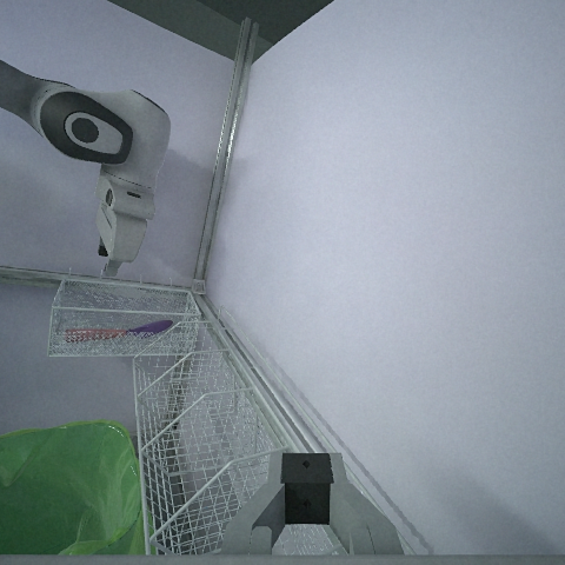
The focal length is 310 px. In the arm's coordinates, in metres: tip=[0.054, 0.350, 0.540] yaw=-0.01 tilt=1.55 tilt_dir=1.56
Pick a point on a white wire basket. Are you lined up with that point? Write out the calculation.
White wire basket: at (166, 526)
Going straight down, the gripper lands: below the image
Gap right in the image ≈ -0.074 m
Gap up in the image ≈ 0.128 m
Image right, in the arm's axes = (cos(yaw), sin(yaw)) = (cos(-0.01), sin(-0.01)) = (1.000, -0.010)
Image up, in the arm's axes = (-sin(yaw), cos(yaw)) = (0.010, 1.000)
Move = gap right · image right + gap up · image up = -0.074 · (1.000, -0.010) + 0.128 · (0.010, 1.000) = (-0.073, 0.129) m
Goal = tip + move = (0.054, 0.350) + (-0.073, 0.129) = (-0.019, 0.479) m
Length of the move = √((-0.073)² + 0.129²) = 0.148 m
Lined up (within 0.02 m)? 0.148 ≥ 0.02, so no
